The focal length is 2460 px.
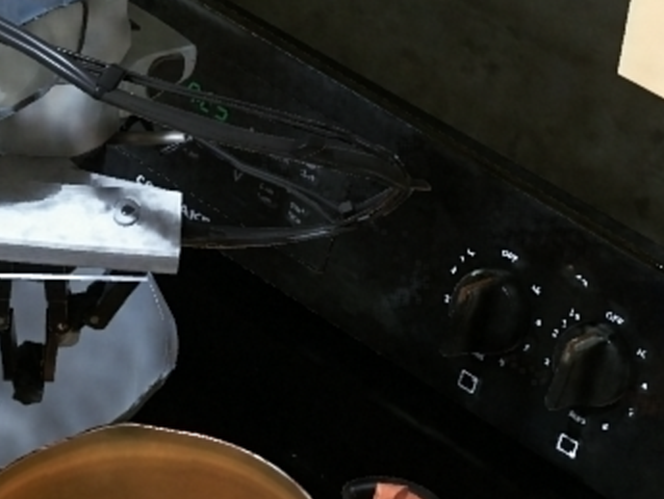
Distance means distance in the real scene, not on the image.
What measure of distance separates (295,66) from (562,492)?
11.77 inches

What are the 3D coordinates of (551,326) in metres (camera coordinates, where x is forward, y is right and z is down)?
(1.388, 0.123, 0.043)

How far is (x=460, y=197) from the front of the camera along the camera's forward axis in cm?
141.1

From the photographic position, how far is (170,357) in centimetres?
150.6

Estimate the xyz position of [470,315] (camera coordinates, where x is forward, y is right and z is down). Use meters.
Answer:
(1.376, 0.077, 0.036)

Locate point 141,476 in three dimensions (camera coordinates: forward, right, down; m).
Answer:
(1.431, -0.111, 0.132)

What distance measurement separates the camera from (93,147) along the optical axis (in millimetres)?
1247

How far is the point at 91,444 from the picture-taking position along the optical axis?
4.624 feet

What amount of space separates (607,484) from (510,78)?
0.259m

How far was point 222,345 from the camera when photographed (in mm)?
1609

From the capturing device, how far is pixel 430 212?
4.675ft

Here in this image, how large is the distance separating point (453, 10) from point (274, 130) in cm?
13.0

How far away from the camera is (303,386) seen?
5.142 feet

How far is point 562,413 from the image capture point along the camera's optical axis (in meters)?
1.395

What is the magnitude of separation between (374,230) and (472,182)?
7.6 cm

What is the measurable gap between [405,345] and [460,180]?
0.110 metres

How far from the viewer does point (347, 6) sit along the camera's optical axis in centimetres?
155.2
